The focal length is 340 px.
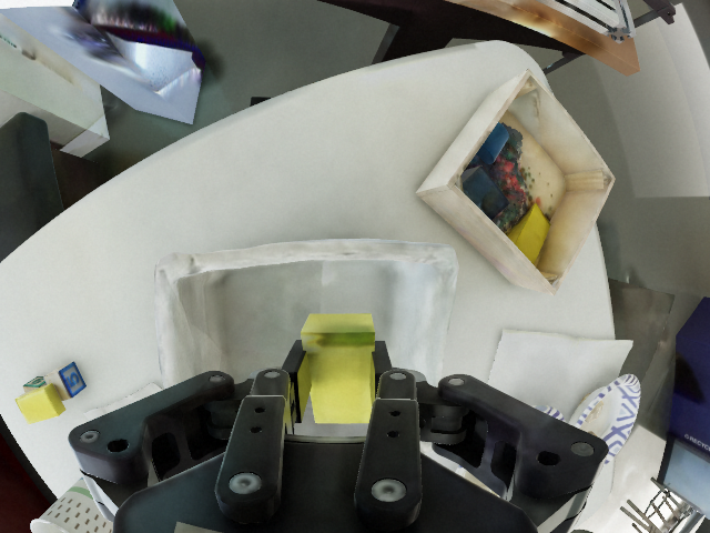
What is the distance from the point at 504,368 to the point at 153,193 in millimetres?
365

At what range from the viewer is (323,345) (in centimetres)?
13.3

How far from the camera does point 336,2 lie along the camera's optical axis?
0.335 m

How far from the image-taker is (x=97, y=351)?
248 millimetres

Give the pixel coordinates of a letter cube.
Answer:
(67, 379)

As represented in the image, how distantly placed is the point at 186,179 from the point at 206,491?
25.2cm

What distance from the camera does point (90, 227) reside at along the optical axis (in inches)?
9.35

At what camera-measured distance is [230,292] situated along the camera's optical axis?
0.840 feet

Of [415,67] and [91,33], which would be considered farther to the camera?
[91,33]

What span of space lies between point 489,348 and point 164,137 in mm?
1037

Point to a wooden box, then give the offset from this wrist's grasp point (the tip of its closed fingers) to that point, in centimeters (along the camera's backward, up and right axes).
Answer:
(566, 181), offset (-14.1, 13.1, 22.4)

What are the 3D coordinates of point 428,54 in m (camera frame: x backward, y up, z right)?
(-0.268, 0.197, 0.069)

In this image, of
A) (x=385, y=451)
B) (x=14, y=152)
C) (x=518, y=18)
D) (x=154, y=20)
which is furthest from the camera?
(x=154, y=20)

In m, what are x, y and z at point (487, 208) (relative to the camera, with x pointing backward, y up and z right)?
(-0.248, 0.045, 0.103)

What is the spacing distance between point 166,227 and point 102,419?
0.711 feet

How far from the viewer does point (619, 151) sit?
1154 millimetres

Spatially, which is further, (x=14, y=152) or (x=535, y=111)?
(x=14, y=152)

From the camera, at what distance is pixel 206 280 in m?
0.225

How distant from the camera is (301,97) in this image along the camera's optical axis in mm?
256

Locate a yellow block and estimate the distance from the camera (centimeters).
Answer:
(350, 339), 13.1 centimeters
